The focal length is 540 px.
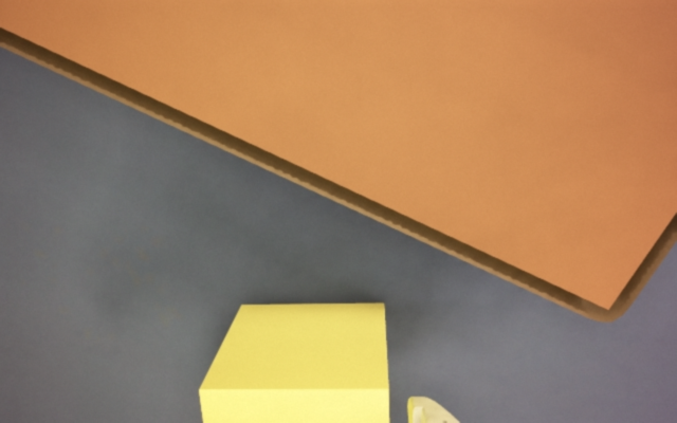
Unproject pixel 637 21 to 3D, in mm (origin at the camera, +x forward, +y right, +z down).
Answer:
(90, 49, -31)

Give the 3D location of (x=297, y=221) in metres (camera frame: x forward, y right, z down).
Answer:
(0.146, -0.011, 0.003)

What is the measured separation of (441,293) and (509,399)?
0.04m

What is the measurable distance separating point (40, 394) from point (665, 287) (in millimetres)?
183

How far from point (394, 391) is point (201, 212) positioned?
0.08 meters

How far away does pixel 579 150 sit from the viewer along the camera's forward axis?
9.7 centimetres

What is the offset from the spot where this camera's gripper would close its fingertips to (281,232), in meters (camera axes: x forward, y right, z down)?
(0.006, -0.017, -0.044)

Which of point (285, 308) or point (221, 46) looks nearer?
point (221, 46)

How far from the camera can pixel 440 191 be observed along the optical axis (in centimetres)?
10.0

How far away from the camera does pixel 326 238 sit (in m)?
0.15

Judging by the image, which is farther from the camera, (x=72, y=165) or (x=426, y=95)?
(x=72, y=165)

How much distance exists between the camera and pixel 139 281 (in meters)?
0.15

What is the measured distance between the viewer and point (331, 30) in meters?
0.09

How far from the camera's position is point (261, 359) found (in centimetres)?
12.6

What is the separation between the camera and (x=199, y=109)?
0.322 ft

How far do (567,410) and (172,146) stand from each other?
5.26 inches

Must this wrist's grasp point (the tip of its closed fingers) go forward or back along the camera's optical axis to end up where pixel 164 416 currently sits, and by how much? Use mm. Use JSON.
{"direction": "forward", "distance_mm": 25}

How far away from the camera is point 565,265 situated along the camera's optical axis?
10.3 centimetres

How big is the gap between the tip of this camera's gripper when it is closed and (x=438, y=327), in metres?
0.03

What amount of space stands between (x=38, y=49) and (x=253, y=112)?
0.154ft

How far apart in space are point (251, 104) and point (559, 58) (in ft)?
0.18

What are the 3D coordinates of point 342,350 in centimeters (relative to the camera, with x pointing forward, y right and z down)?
(12.8, 0.1, 3.3)

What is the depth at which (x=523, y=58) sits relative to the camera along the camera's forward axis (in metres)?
0.09

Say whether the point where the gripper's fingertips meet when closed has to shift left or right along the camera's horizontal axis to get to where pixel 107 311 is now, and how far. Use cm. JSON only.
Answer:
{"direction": "left", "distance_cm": 6.9}

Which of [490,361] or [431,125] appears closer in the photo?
[431,125]
